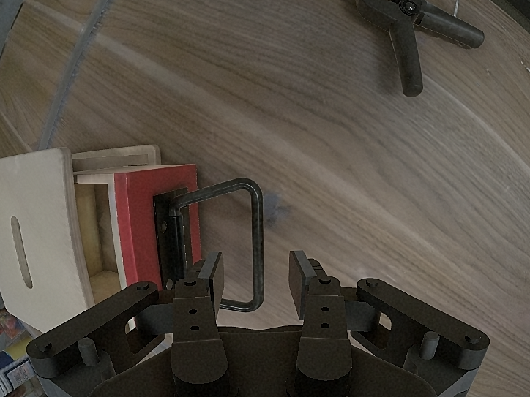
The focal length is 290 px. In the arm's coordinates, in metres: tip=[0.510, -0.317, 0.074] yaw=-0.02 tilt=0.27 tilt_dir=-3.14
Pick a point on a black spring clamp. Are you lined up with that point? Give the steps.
Black spring clamp: pixel (423, 14)
Spot straight below the gripper: (283, 229)
Offset right in the picture ≈ 0.109 m
Offset up in the picture ≈ 0.165 m
Picture right, in the arm's axes = (cos(yaw), sin(yaw)) = (cos(-0.02), sin(-0.02)) = (1.000, -0.020)
Picture up, in the arm's axes = (-sin(yaw), cos(yaw)) = (0.020, 1.000)
Move = offset right × picture right + offset up × picture up = 0.109 × (1.000, -0.020) + 0.165 × (0.020, 1.000) = (0.112, 0.163) m
New position = tip + move = (0.510, -0.317) + (0.112, 0.163) = (0.622, -0.154) m
Length of the move = √(0.112² + 0.163²) = 0.198 m
Lined up (within 0.02 m)? 0.198 ≥ 0.02, so no
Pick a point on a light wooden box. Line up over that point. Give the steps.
Light wooden box: pixel (39, 225)
Spot straight below the gripper: (283, 229)
Offset right in the picture ≈ -0.143 m
Offset up in the picture ≈ 0.018 m
Picture right, in the arm's axes = (cos(yaw), sin(yaw)) = (cos(-0.02), sin(-0.02)) = (1.000, -0.020)
Picture up, in the arm's axes = (-sin(yaw), cos(yaw)) = (0.020, 1.000)
Move = offset right × picture right + offset up × picture up = -0.143 × (1.000, -0.020) + 0.018 × (0.020, 1.000) = (-0.143, 0.021) m
New position = tip + move = (0.510, -0.317) + (-0.143, 0.021) = (0.367, -0.296) m
Length of the move = √((-0.143)² + 0.021²) = 0.145 m
Lined up already (within 0.02 m)? 0.145 ≥ 0.02, so no
